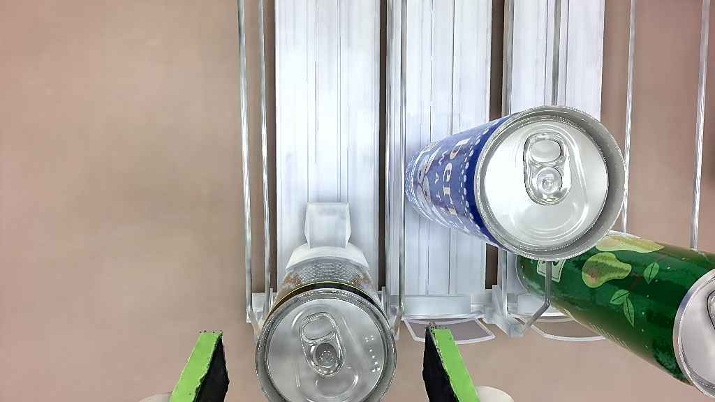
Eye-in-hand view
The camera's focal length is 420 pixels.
<question>Tell me the width of the blue water can at 536,213 in the real world. Report lengths in mm. Number only.</question>
<answer>51</answer>
